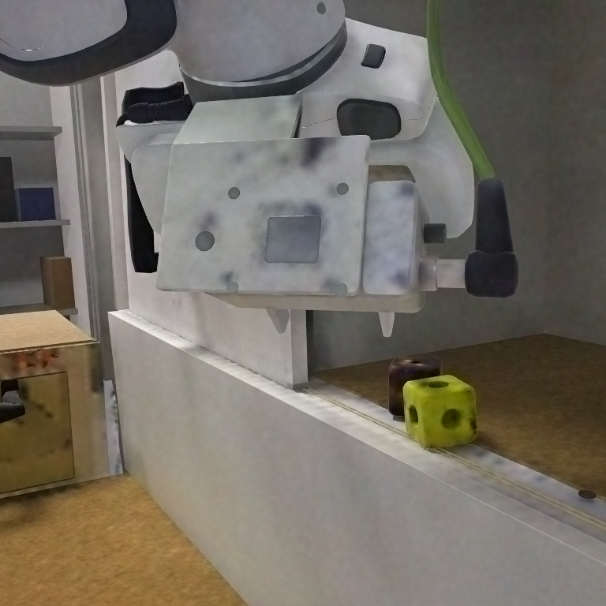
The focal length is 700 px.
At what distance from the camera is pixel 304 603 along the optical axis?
578 mm

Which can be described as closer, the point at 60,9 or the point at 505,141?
the point at 60,9

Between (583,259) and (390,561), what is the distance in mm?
420

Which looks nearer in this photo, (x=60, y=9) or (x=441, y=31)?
(x=60, y=9)

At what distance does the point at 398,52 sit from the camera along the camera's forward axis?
0.352 meters

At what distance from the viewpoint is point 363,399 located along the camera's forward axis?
22.01 inches

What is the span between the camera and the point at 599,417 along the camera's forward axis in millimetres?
496

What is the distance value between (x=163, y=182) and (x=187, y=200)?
129 mm

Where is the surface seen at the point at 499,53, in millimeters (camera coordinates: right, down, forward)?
(197, -251, 704)

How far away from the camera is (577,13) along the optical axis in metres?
0.706

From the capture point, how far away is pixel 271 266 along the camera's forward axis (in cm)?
27.9

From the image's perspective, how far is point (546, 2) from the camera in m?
0.727

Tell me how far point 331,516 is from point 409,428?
100mm

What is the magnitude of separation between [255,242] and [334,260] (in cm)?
3.4

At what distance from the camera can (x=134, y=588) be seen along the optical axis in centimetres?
73.5

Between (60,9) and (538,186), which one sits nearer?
(60,9)

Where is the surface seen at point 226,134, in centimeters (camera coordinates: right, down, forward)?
(-3.3, -7.2, 30.0)
